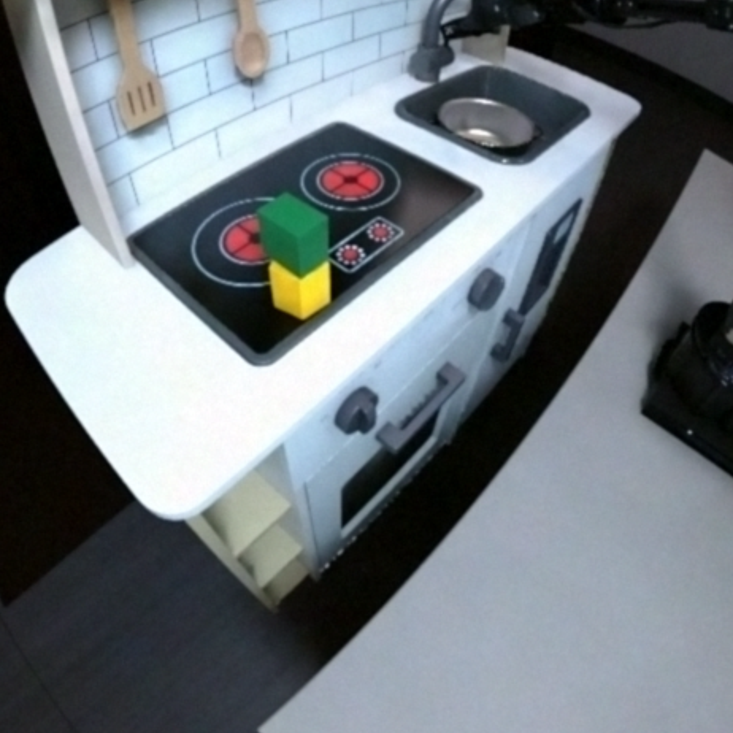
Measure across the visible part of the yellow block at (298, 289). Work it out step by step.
Real size ≈ 4.0 cm
Edge pixels: (271, 289), (329, 289)
Apparent size = 329 − 271 = 58 px
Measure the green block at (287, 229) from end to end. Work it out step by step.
Real size ≈ 5.6 cm
Edge pixels: (258, 209), (328, 258)
Apparent size = √((328 − 258)² + (258 − 209)²) = 85 px
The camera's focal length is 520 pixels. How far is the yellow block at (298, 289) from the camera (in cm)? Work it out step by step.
Distance from the camera = focal length × real size / apparent size = 520 × 4.0 / 58 = 35.9 cm
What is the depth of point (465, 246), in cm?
41.3
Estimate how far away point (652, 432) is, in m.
0.43
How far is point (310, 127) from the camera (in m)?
0.53
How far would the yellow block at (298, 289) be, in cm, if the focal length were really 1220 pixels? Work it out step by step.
Distance from the camera = focal length × real size / apparent size = 1220 × 4.0 / 58 = 84.1 cm
